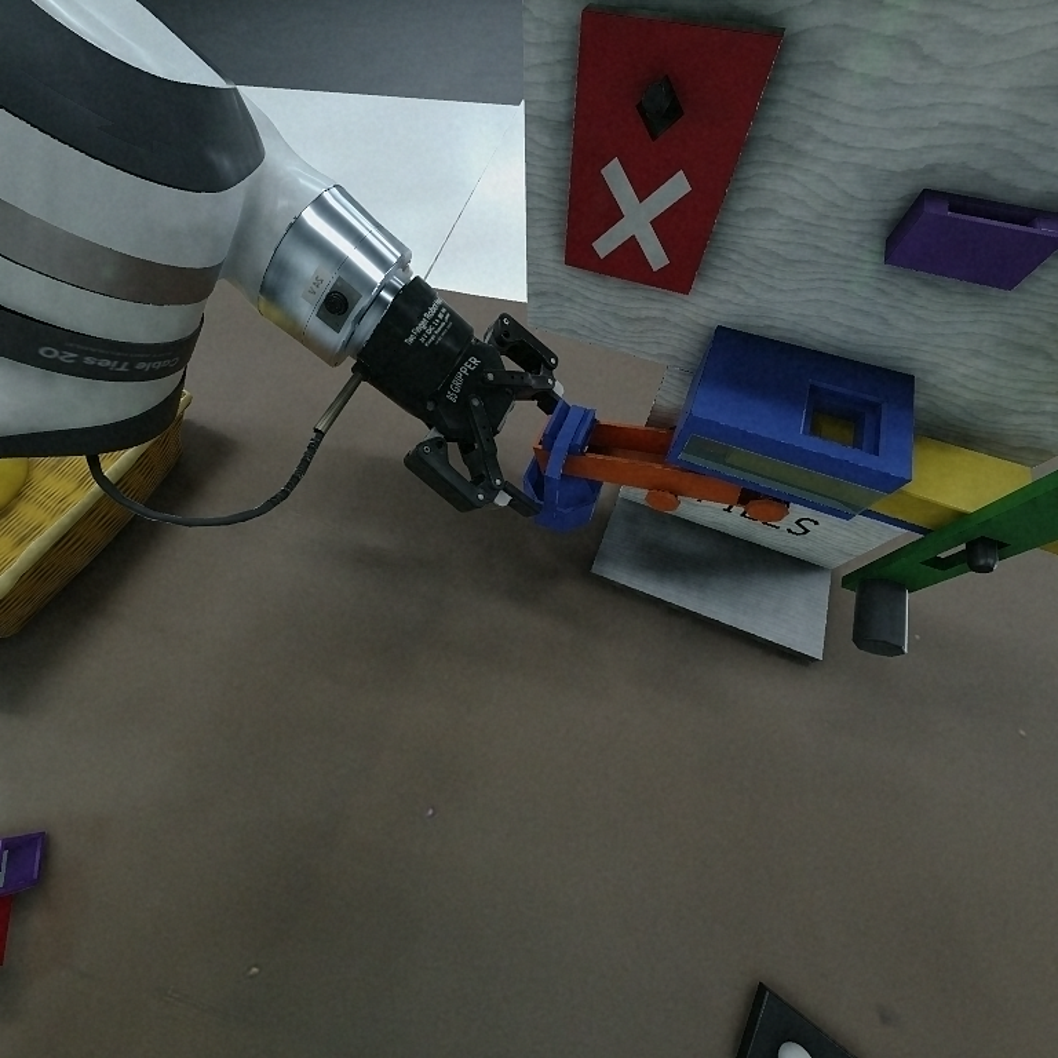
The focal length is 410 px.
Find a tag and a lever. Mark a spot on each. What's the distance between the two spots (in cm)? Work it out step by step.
Tag: pixel (628, 168), depth ≈ 16.3 cm
Lever: pixel (883, 587), depth ≈ 23.2 cm
Offset across the image ≈ 24.2 cm
Depth offset = 23.2 - 16.3 = 6.9 cm
Distance = √(offset across the image² + depth offset²) = √(24.2² + 6.9²) = 25.2 cm
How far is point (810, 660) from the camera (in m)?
0.341
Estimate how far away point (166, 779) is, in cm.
30.3
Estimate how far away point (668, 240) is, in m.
0.179
